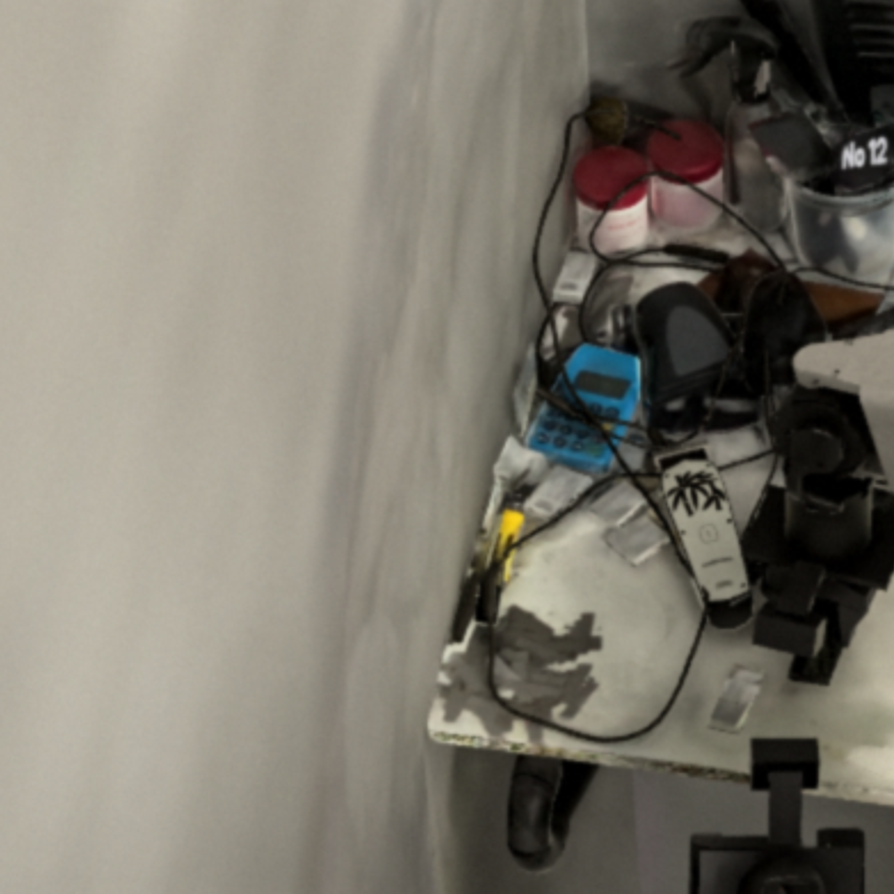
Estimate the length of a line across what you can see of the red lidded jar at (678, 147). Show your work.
Physical size ~ 5.9 cm
Edges: (652, 135), (722, 167)
Size in the image = sqrt((722 - 652)**2 + (167 - 135)**2) = 77 px
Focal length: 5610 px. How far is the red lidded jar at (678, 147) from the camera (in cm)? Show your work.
Depth = focal length * physical size / size in the image = 5610 * 5.9 / 77 = 429.9 cm
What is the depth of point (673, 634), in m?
3.846
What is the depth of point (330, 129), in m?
3.275
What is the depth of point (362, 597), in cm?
353.6
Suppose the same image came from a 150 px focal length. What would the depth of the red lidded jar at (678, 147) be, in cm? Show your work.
Depth = focal length * physical size / size in the image = 150 * 5.9 / 77 = 11.5 cm
